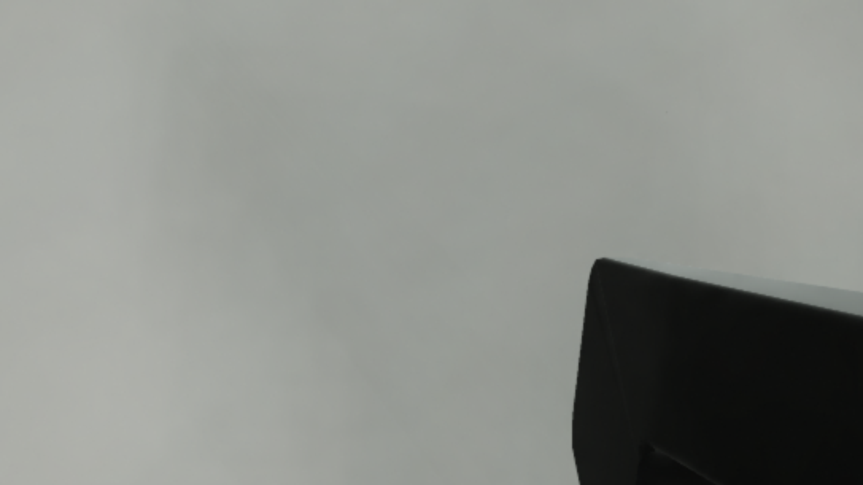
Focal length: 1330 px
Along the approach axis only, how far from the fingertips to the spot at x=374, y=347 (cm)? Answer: roughly 16.3 cm
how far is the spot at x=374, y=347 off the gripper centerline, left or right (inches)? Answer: right by 1.3 in
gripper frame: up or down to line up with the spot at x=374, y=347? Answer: down
